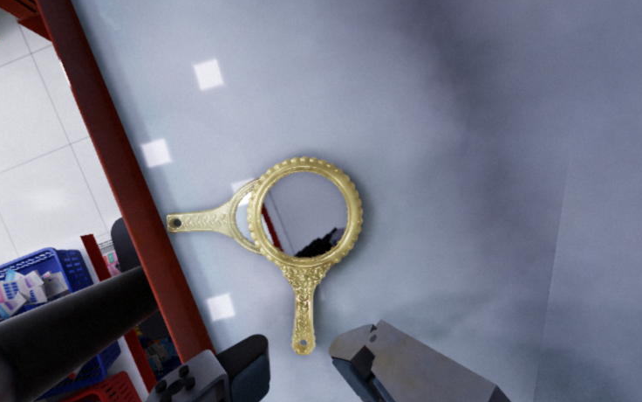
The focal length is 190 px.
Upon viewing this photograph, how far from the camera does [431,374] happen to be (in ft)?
0.210

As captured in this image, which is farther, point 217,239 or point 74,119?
point 74,119

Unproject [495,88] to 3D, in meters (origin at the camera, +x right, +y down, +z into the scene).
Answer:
(0.138, -0.089, 0.158)

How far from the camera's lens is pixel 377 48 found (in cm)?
15.6

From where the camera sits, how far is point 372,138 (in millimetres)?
158

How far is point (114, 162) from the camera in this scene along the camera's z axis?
14.0cm

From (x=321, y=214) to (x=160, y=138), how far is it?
0.481 ft

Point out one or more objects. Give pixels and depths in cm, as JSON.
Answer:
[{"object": "round gold hand mirror", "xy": [306, 217], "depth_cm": 14.5}]

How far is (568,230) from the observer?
16.3 cm

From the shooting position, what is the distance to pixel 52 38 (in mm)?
128

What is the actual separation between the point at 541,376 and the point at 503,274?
92mm

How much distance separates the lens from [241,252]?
0.161m

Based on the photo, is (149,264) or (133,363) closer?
(149,264)

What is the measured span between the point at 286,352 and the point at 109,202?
1695 mm

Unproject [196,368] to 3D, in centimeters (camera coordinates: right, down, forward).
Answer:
(-5.7, 7.6, 8.7)

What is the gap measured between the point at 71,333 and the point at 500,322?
697mm

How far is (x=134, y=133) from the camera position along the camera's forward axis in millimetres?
156

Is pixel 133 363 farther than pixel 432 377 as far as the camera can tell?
Yes
